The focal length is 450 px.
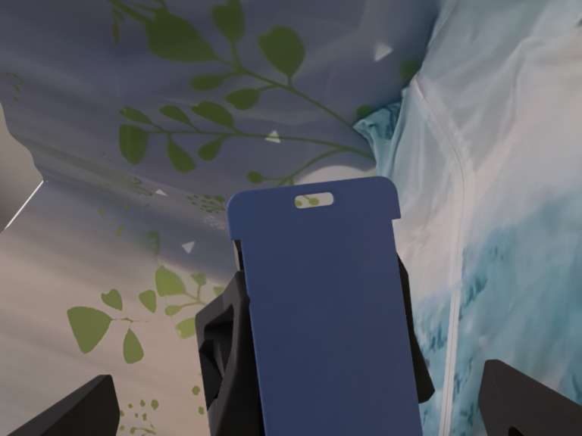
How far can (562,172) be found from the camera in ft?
0.97

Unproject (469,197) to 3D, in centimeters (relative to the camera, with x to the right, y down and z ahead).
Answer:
(17.1, -2.0, 43.0)

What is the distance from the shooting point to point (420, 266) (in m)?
0.49

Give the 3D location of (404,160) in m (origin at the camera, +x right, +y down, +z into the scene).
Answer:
(0.137, -0.070, 0.543)

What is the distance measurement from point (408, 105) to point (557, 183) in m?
0.25

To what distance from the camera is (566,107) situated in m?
0.32

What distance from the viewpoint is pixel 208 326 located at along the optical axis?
21.9 cm

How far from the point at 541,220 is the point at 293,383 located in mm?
218

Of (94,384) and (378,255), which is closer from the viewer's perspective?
(94,384)

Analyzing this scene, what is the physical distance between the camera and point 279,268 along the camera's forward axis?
0.549ft

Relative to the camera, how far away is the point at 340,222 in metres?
0.17

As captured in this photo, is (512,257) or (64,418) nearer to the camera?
(64,418)

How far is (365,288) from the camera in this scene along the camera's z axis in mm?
172

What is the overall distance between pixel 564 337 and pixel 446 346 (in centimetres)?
13.9

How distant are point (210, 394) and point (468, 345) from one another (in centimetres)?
21.4

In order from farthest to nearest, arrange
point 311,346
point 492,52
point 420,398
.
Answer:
point 492,52
point 420,398
point 311,346

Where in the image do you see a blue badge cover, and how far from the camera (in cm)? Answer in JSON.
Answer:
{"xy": [322, 381], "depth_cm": 16.7}

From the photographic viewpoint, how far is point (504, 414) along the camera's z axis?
0.318ft
